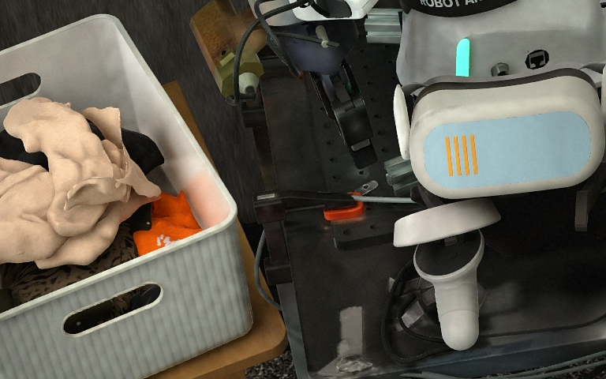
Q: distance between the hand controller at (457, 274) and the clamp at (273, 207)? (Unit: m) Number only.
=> 0.23
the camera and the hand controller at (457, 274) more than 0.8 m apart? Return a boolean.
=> True
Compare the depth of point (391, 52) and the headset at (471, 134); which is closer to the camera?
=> headset at (471, 134)
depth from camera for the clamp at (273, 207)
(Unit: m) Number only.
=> 2.12
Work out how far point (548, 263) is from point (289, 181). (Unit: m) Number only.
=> 0.28
